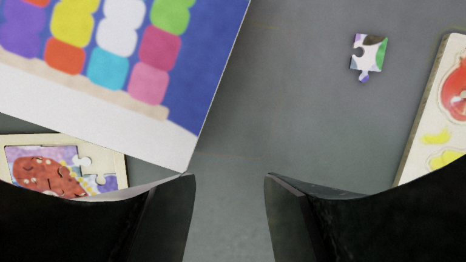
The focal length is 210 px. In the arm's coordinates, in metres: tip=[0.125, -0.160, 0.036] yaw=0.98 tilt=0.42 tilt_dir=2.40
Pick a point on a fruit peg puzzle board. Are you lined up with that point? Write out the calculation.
Fruit peg puzzle board: pixel (439, 137)
Spot straight below the gripper: (223, 132)
Offset right in the picture ≈ 0.210 m
Offset up in the picture ≈ -0.007 m
Picture right, in the arm's axes = (cos(yaw), sin(yaw)) = (cos(0.98), sin(0.98)) = (0.557, 0.830)
Picture up, in the arm's axes = (-sin(yaw), cos(yaw)) = (-0.830, 0.557)
Move = offset right × picture right + offset up × picture up = 0.210 × (0.557, 0.830) + (-0.007) × (-0.830, 0.557) = (0.123, 0.170) m
Goal = tip + move = (0.125, -0.160) + (0.123, 0.170) = (0.248, 0.010) m
Length of the move = √(0.123² + 0.170²) = 0.210 m
Lined up (within 0.02 m)? 0.210 ≥ 0.02, so no
